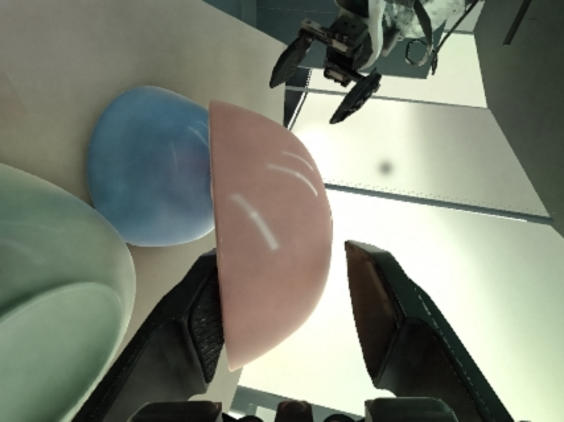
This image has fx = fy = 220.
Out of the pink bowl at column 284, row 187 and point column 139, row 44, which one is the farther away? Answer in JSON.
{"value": "point column 139, row 44"}
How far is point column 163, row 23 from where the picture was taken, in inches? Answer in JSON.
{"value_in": 6.9}
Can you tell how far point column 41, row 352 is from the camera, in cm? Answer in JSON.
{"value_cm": 7.9}
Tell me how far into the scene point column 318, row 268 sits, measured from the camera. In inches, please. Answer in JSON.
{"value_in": 3.3}
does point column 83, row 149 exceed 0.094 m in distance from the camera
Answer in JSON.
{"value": true}
